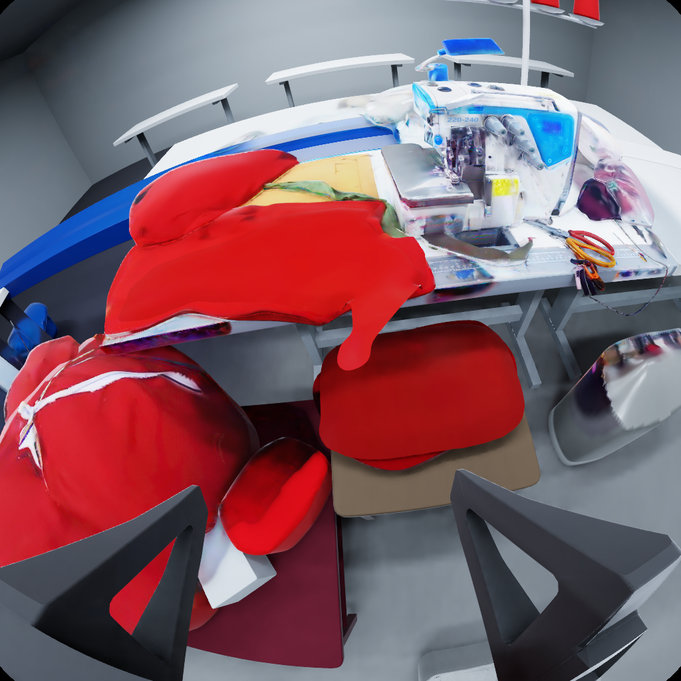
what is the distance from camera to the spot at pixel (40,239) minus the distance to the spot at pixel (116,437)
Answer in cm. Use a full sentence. The depth gap between the spot at pixel (116,437) and the farther spot at pixel (40,239) is 50 cm.
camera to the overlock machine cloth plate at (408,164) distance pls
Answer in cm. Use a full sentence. The overlock machine cloth plate at (408,164) has a depth from the camera of 50 cm.
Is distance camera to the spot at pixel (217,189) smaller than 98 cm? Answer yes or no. yes
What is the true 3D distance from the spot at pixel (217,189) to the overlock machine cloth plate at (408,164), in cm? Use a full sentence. The spot at pixel (217,189) and the overlock machine cloth plate at (408,164) are 42 cm apart.
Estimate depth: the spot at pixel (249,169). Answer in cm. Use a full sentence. The z-distance from the camera to the spot at pixel (249,169) is 68 cm.
